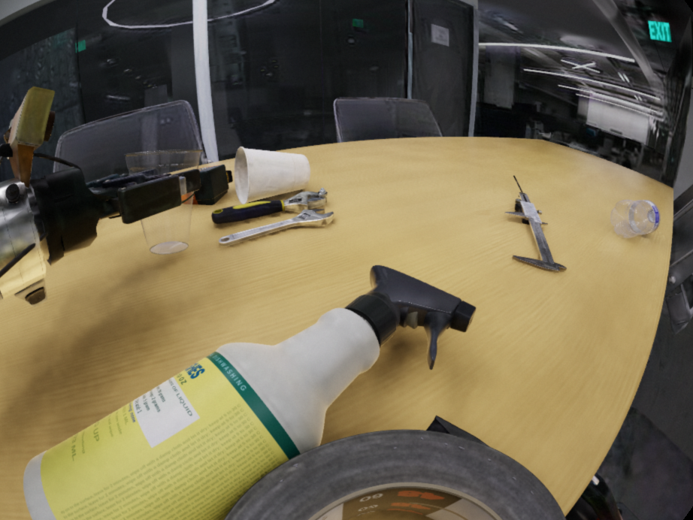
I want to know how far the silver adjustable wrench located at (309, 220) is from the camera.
36.5 cm
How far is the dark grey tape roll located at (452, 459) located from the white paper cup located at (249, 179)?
40.6 cm
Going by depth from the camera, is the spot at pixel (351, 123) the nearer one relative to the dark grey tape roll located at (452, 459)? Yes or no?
no
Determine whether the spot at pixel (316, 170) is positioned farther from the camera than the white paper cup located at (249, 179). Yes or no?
yes
